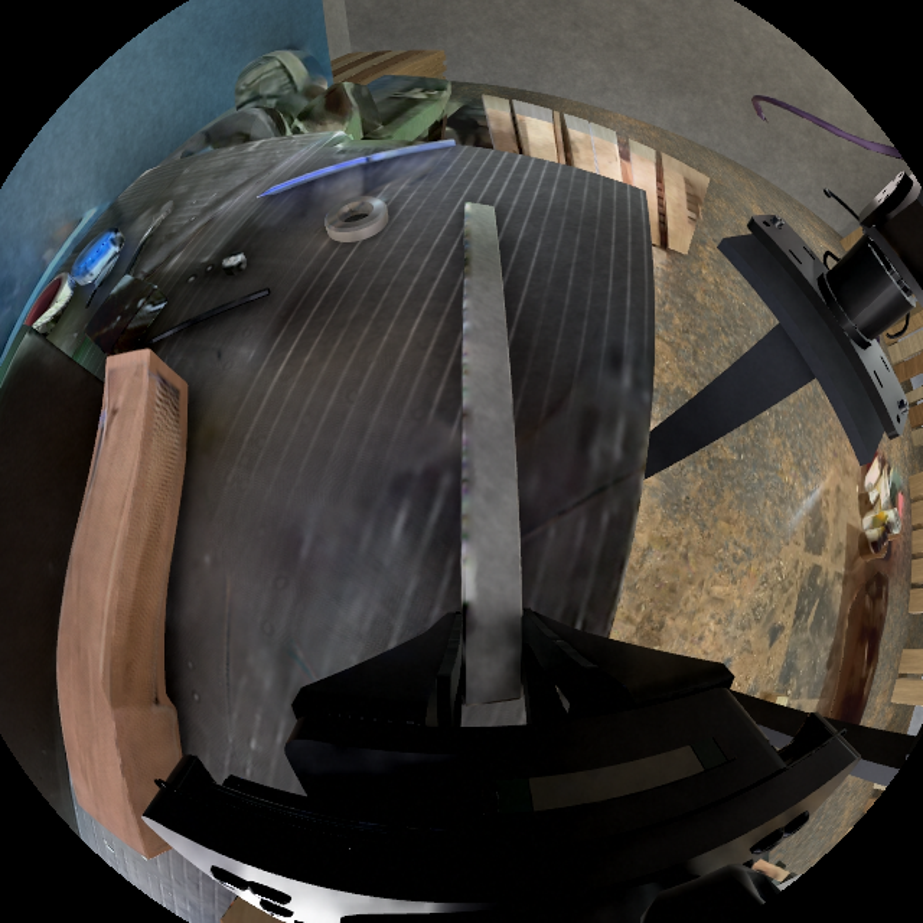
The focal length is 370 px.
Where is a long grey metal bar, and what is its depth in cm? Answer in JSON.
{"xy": [483, 316], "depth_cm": 16.0}
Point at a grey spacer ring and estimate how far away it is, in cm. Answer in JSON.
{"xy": [364, 206], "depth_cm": 21.1}
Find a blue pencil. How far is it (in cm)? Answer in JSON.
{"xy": [310, 176], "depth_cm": 23.1}
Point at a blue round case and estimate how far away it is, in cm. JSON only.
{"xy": [95, 261], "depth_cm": 20.5}
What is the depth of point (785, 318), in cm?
18.9
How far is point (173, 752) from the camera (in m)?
0.106
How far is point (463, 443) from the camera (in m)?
0.134
